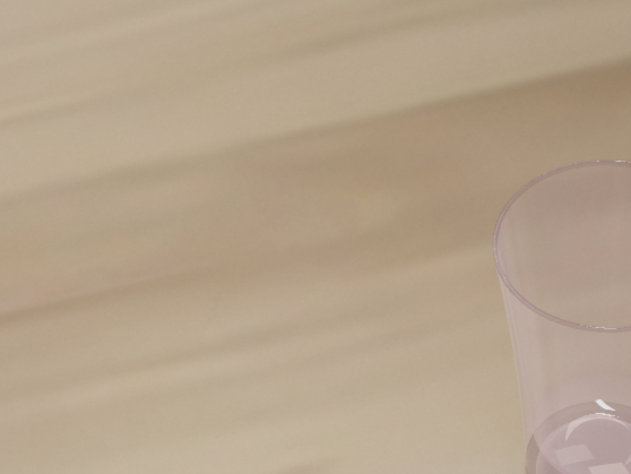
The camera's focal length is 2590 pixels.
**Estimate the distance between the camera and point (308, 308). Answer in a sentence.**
As far as I can tell, point (308, 308) is 44.4 cm from the camera.

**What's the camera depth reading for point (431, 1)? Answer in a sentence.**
Point (431, 1) sits 49.4 cm from the camera.

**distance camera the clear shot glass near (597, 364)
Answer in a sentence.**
The range from the camera to the clear shot glass near (597, 364) is 37.4 cm.

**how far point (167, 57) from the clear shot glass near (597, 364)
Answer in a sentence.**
Measured in 3D, the distance from point (167, 57) to the clear shot glass near (597, 364) is 14.3 cm.

